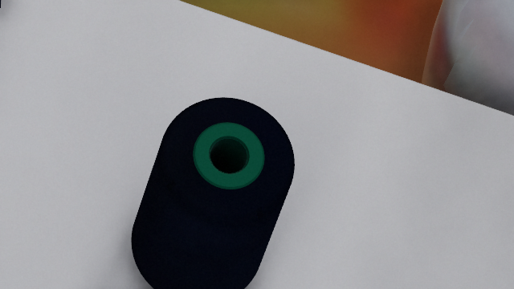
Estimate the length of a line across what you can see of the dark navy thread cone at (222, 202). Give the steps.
Physical span ~ 5.6 cm
Edges: (149, 177), (276, 221)
Apparent span = sqrt((276 - 149)**2 + (221 - 177)**2) = 134 px
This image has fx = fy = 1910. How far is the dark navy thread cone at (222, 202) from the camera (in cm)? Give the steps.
Distance = focal length * physical span / apparent span = 1910 * 5.6 / 134 = 79.8 cm
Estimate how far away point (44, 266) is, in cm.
87.2
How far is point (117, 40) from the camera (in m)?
0.919
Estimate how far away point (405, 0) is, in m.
1.097
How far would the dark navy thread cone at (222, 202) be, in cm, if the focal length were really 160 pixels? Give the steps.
Distance = focal length * physical span / apparent span = 160 * 5.6 / 134 = 6.7 cm
